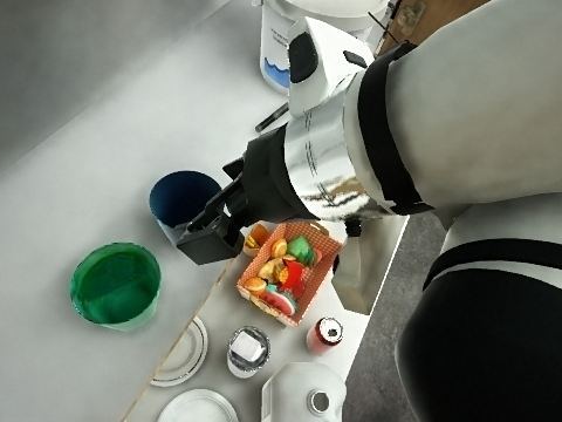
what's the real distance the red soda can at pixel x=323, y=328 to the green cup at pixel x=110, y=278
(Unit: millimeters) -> 559 mm.
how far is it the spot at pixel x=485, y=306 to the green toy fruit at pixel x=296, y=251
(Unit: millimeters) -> 834 mm.
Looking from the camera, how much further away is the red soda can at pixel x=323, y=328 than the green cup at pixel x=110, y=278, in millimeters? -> 444 mm.
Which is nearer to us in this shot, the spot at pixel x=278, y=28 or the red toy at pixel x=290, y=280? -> The spot at pixel x=278, y=28.
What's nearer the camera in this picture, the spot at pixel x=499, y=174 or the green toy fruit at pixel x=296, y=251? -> The spot at pixel x=499, y=174.
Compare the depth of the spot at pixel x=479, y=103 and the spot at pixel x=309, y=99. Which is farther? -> The spot at pixel x=309, y=99.
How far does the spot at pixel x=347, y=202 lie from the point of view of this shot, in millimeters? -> 203 mm.
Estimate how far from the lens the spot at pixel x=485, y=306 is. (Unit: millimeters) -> 136 mm.
